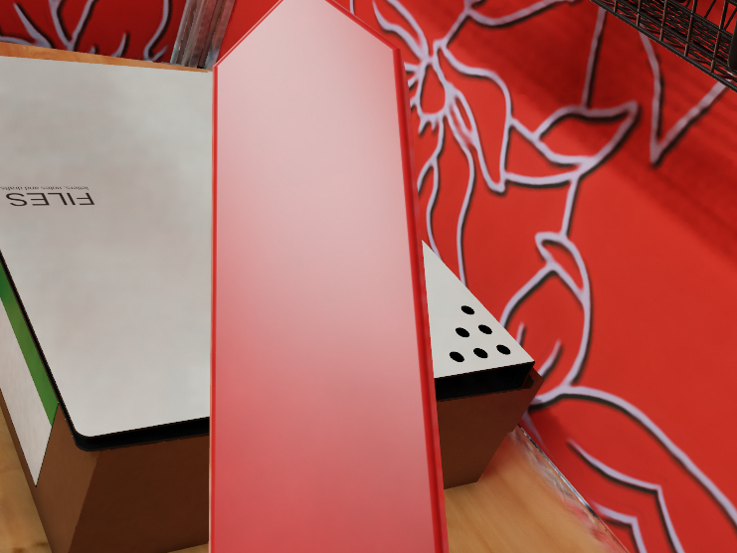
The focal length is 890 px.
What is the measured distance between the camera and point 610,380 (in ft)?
1.765

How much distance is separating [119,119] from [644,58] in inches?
12.06

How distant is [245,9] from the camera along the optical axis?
85.9 cm

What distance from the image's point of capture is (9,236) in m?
0.398

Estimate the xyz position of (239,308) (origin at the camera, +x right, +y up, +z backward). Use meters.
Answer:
(-0.014, -0.004, -0.097)

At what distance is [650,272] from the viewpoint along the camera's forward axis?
1.694 feet

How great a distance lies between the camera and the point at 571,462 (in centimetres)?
56.4

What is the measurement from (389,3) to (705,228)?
325mm

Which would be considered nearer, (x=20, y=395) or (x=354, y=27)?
(x=354, y=27)

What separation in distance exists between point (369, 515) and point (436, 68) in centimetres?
59.2

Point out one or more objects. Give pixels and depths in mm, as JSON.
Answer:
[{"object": "red pointed block", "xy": [282, 412], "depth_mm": 95}]

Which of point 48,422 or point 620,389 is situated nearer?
point 48,422

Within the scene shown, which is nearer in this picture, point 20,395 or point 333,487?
point 333,487

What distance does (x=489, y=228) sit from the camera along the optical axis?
61.4 centimetres

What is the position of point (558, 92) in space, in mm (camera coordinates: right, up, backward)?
(121, 117, -567)

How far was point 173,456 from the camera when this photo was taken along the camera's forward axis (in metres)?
0.353

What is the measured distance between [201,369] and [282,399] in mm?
281

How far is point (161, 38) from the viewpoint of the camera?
0.895 m
